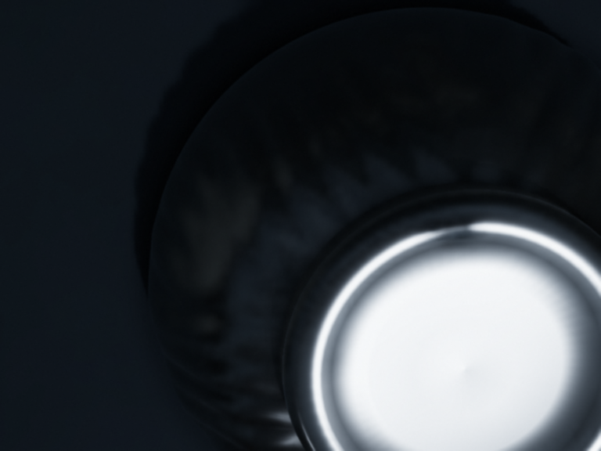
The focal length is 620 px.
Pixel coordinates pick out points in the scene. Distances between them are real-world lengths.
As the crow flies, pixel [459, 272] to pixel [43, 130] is 95 mm.
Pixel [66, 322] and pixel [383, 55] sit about 95 mm from each other.
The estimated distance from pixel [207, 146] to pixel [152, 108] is 26 mm.
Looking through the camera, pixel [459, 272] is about 93 mm away.
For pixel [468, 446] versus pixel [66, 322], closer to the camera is pixel [468, 446].
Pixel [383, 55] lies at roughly 108 mm from the camera.
